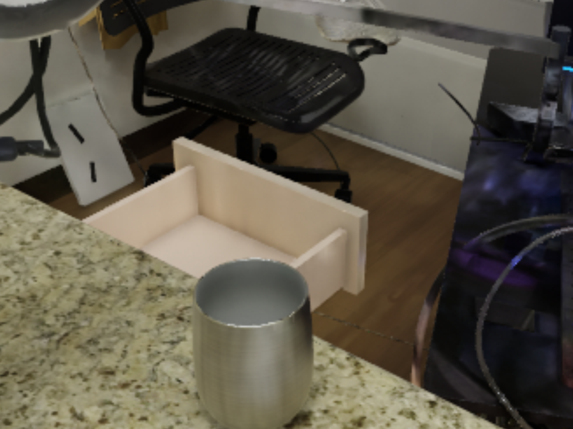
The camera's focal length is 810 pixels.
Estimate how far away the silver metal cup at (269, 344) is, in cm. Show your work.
Real size ≈ 8.3 cm
Endpoints: (192, 344), (313, 344)
Size in the image = 313 − 192 = 121 px
Depth = focal length × real size / size in the image = 810 × 8.3 / 121 = 55.6 cm
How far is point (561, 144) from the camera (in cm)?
126.7
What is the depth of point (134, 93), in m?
2.010
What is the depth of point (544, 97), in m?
1.197
